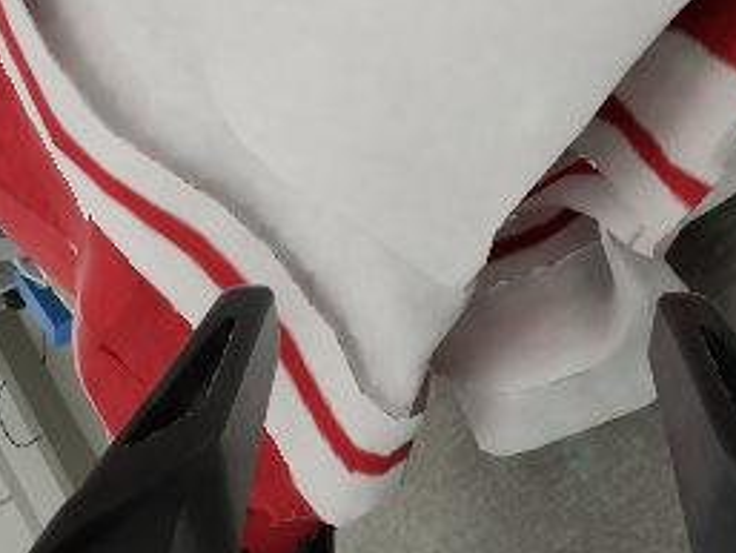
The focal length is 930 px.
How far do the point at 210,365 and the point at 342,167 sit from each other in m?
0.029

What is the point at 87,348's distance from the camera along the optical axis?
15.0 centimetres

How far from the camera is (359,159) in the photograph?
104 millimetres

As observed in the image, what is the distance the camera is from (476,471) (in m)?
0.234

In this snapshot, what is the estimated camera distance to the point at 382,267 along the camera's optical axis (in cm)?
11.3

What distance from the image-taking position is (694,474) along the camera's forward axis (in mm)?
80

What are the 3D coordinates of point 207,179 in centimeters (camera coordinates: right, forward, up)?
(-2.2, 12.8, 1.3)

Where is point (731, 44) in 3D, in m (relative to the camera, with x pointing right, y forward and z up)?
(0.041, 0.103, 0.026)

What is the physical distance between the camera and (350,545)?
0.337 metres

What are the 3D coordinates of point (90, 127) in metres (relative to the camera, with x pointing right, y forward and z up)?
(-0.037, 0.126, 0.020)

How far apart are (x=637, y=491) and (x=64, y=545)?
145mm

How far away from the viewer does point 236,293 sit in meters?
0.095

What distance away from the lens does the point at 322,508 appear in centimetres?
13.3

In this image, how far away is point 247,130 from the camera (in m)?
0.110
